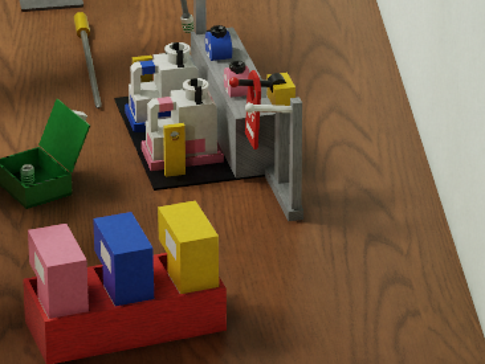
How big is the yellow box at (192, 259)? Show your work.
Actual size ~ 10.8 cm
Edges: (182, 202), (198, 291)
Size in pixels = sqrt((198 - 182)**2 + (291 - 202)**2) = 90 px
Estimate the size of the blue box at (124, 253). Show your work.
Actual size ~ 10.7 cm
Edges: (117, 214), (133, 303)
Size in pixels = sqrt((133 - 117)**2 + (303 - 214)**2) = 90 px
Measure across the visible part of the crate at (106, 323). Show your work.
Actual size ~ 23.3 cm
Edges: (26, 323), (225, 287)
Size in pixels = sqrt((225 - 26)**2 + (323 - 287)**2) = 202 px
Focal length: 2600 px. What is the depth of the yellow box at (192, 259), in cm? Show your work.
Distance from the camera = focal length * actual size / size in pixels = 2600 * 10.8 / 90 = 312.0 cm
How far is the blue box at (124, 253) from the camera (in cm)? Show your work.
Distance from the camera = focal length * actual size / size in pixels = 2600 * 10.7 / 90 = 309.1 cm
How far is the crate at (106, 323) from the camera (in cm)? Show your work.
Distance from the camera = focal length * actual size / size in pixels = 2600 * 23.3 / 202 = 299.9 cm
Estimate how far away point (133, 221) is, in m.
2.990
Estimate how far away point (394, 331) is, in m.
3.021
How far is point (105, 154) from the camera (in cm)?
338.5
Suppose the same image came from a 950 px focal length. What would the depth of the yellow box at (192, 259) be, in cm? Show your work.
Distance from the camera = focal length * actual size / size in pixels = 950 * 10.8 / 90 = 114.0 cm
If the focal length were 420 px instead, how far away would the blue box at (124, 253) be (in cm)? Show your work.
Distance from the camera = focal length * actual size / size in pixels = 420 * 10.7 / 90 = 49.9 cm
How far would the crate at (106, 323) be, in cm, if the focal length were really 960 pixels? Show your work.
Distance from the camera = focal length * actual size / size in pixels = 960 * 23.3 / 202 = 110.7 cm
